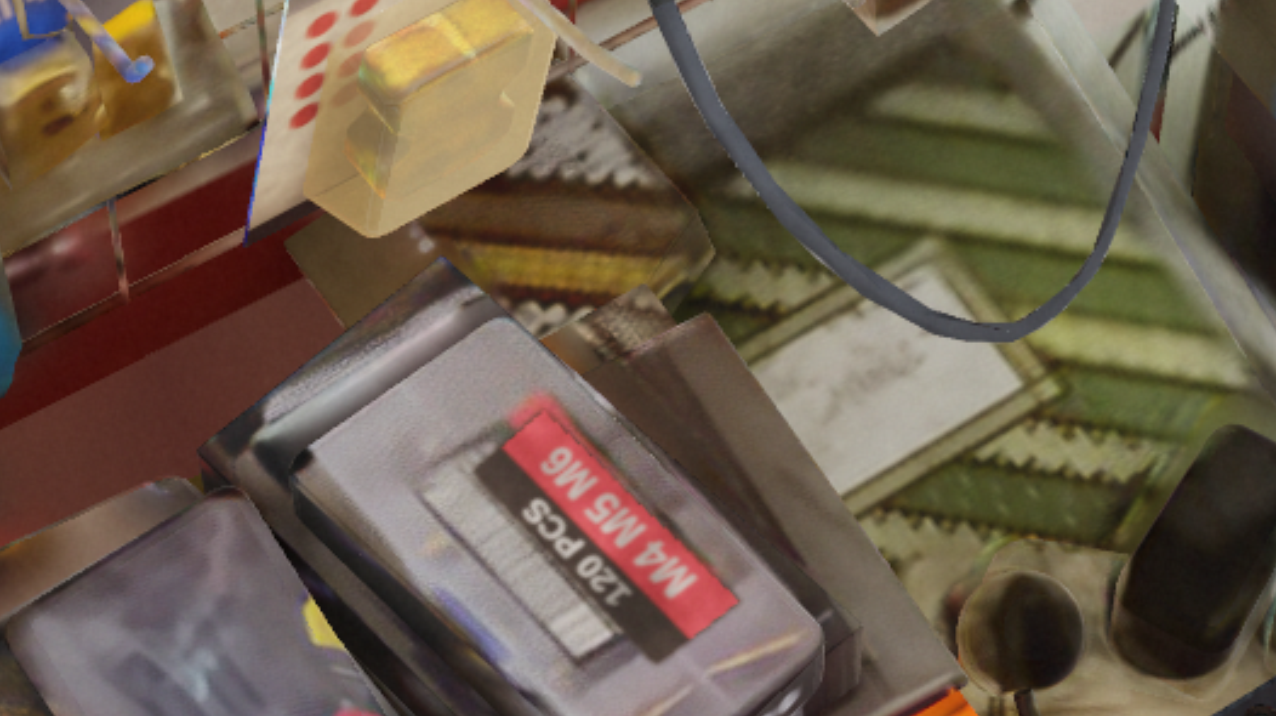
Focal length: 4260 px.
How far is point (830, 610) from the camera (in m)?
1.00
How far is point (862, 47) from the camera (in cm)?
139.2
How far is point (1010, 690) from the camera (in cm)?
121.7
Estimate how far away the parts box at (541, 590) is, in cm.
96.6
